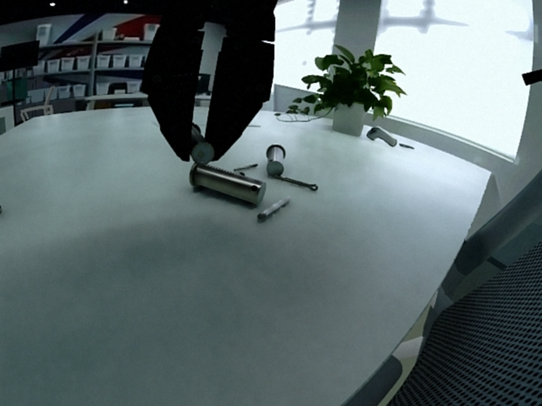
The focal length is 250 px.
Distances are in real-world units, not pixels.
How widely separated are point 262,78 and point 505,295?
0.776 feet

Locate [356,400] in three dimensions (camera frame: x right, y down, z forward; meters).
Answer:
(0.127, 0.291, 0.266)

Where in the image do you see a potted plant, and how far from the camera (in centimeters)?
[342,88], 84.9 centimeters

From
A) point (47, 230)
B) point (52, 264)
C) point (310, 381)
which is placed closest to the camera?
point (310, 381)

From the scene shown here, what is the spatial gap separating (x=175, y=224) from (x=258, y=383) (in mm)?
118

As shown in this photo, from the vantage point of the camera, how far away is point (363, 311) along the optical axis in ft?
0.364

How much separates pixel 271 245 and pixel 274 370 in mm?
85

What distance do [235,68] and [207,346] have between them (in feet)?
0.438

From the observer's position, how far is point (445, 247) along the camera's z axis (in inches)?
7.18

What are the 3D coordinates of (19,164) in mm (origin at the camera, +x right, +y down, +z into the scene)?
(-344, -53, 208)

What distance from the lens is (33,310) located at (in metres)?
0.068

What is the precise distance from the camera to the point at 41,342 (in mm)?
57

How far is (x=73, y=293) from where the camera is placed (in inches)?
3.40

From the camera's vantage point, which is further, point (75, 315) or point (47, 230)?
point (47, 230)

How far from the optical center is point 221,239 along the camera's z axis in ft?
0.501

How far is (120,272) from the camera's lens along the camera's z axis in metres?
0.108

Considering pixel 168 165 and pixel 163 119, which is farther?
pixel 168 165

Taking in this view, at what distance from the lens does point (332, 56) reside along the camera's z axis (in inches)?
32.37
